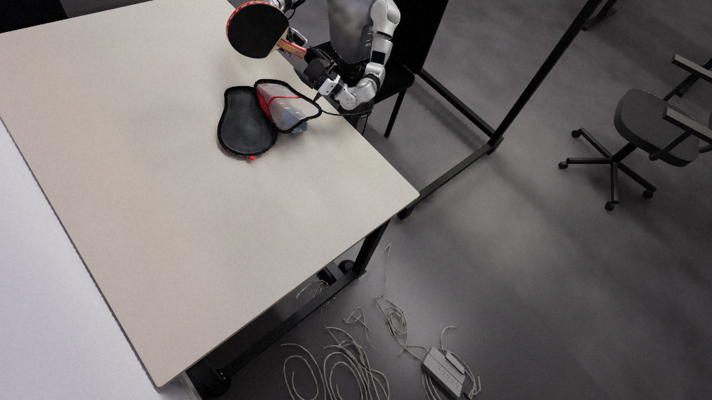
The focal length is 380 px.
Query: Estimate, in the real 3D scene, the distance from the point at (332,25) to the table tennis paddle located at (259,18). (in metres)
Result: Just about 0.49 meters.
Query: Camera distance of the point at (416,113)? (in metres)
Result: About 2.45 meters from the camera.
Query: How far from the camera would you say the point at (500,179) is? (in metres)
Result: It's roughly 2.27 meters from the lens.
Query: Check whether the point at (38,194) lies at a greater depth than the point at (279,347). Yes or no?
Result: no
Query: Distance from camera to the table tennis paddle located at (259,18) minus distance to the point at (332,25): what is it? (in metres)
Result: Depth difference is -0.43 meters.
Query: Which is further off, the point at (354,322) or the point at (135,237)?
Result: Looks like the point at (354,322).
